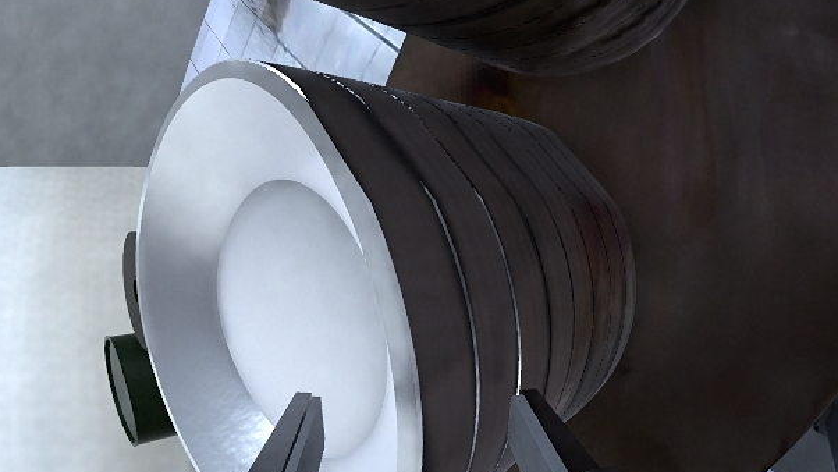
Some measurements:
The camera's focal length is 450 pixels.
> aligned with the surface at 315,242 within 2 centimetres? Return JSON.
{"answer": false}
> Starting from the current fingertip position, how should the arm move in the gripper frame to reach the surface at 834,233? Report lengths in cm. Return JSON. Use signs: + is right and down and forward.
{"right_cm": 26.6, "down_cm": -3.3, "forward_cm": 8.0}
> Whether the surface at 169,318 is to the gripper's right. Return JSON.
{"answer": false}
